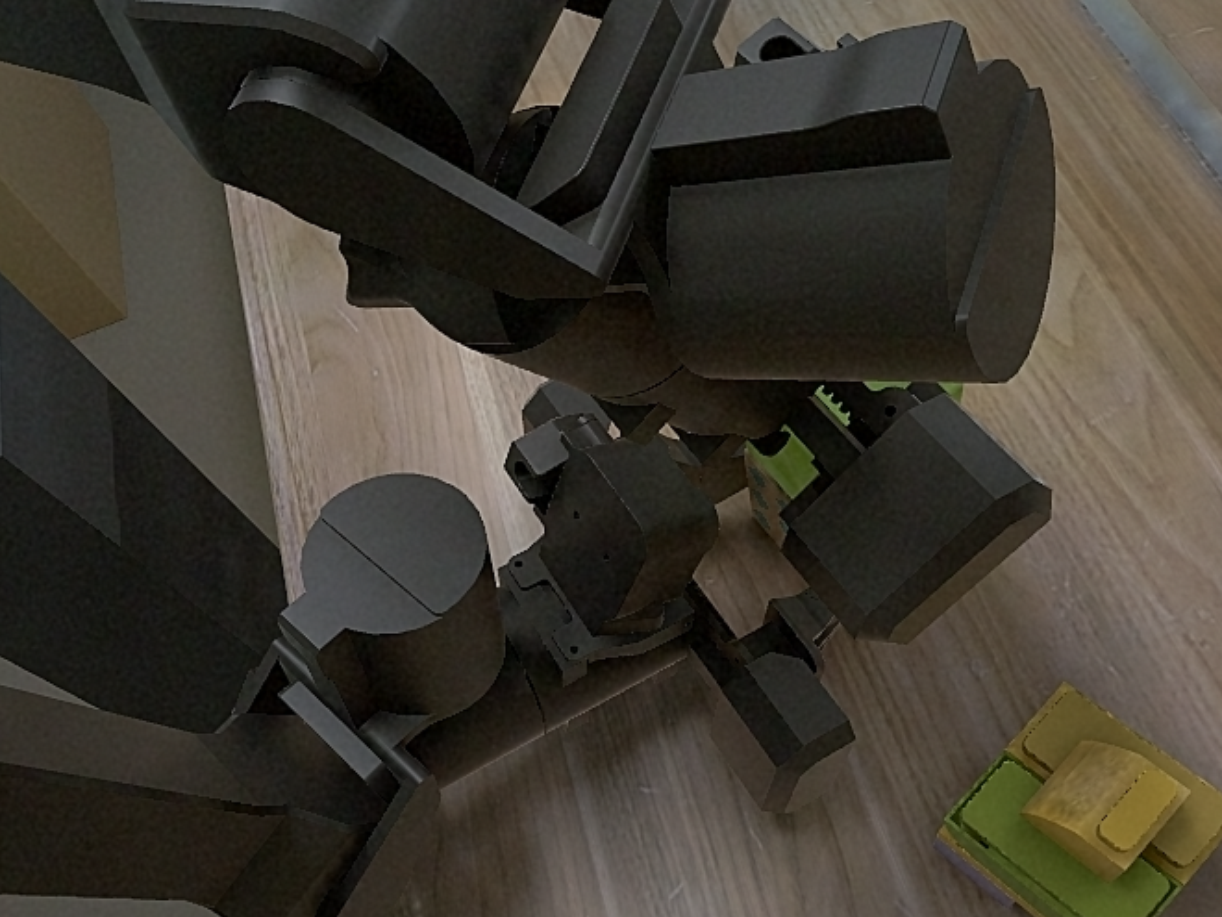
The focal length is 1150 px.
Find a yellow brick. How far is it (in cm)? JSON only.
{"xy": [1128, 803], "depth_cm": 34.0}
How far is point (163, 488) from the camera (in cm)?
83.4
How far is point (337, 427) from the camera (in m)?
0.576
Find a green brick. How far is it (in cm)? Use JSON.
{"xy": [1045, 879], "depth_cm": 36.3}
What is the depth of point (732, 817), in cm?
44.7
